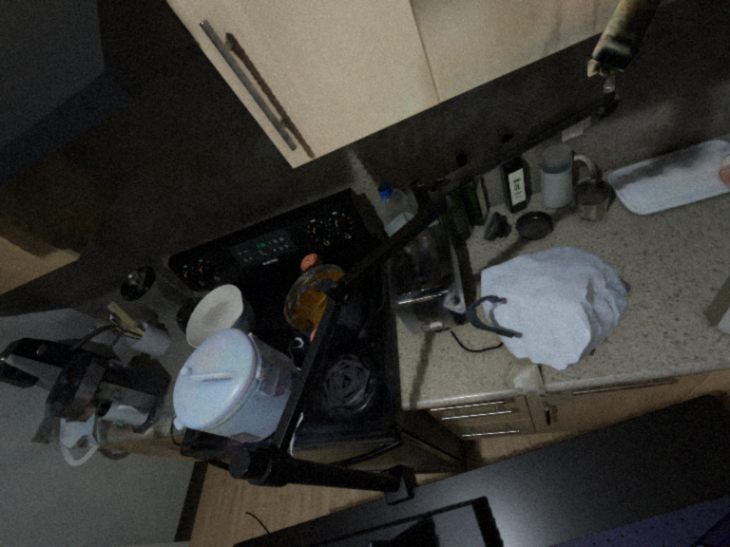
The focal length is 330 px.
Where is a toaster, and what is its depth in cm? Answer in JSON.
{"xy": [420, 293], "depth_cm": 85.0}
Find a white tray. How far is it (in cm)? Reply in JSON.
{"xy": [701, 178], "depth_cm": 85.7}
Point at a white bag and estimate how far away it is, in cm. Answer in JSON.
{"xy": [519, 292], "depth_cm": 75.2}
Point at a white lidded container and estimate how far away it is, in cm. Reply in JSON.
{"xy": [233, 363], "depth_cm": 82.8}
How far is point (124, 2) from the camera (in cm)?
39.8
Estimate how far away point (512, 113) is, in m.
0.86
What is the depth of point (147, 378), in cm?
127.5
